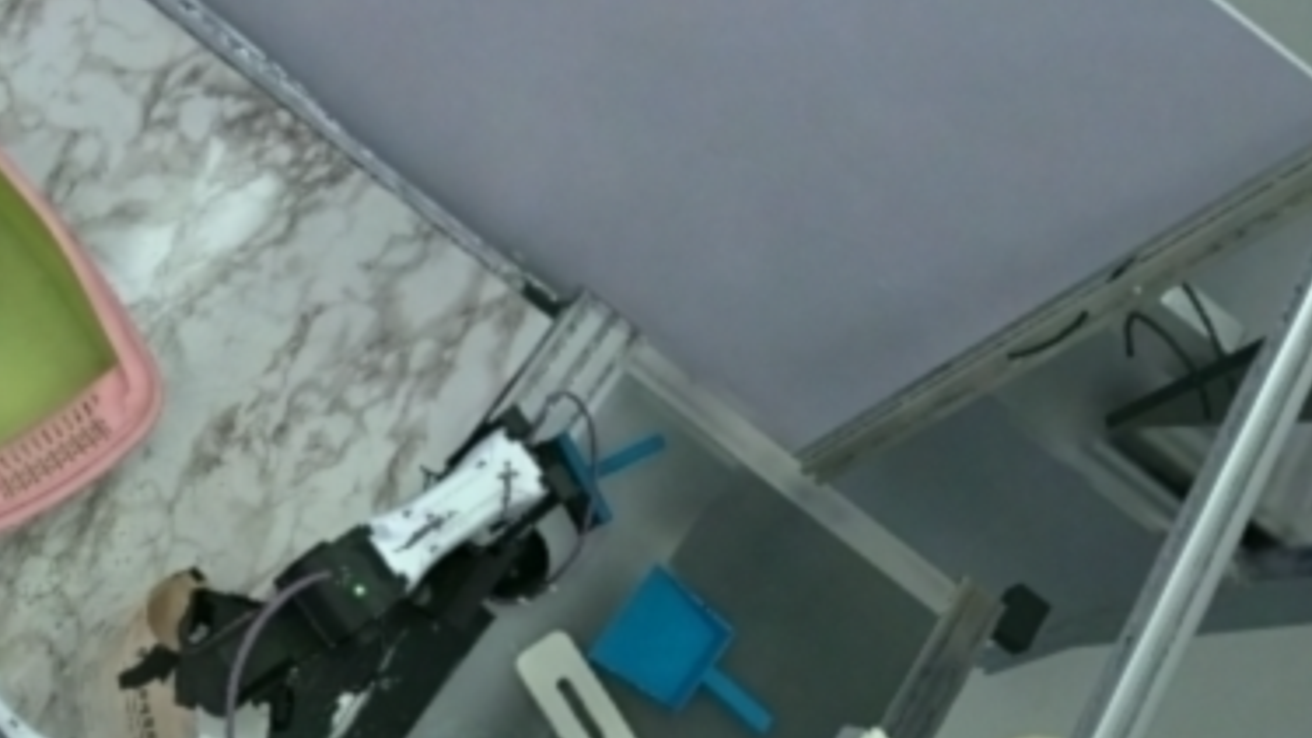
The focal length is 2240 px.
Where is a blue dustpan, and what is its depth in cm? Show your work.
Position in the image: (645, 641)
Edges: (623, 611), (771, 723)
Size in the image = sqrt((771 - 623)^2 + (723 - 611)^2) = 186 px
Real size: about 19.0 cm
Distance from the camera = focal length * real size / size in the image = 2240 * 19.0 / 186 = 228.8 cm
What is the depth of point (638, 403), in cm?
240.8
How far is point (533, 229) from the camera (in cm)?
239.8
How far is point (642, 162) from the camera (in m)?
2.184
